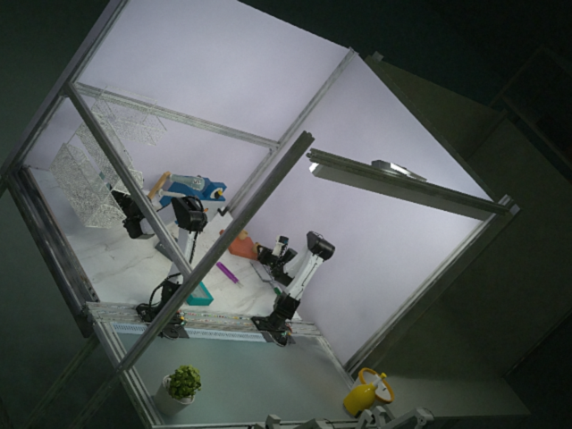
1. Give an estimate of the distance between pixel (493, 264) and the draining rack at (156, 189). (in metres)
2.10
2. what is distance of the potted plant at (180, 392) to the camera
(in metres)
3.14
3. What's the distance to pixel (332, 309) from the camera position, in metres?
4.27
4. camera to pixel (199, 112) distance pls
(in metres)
4.15
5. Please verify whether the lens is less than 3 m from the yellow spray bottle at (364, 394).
no
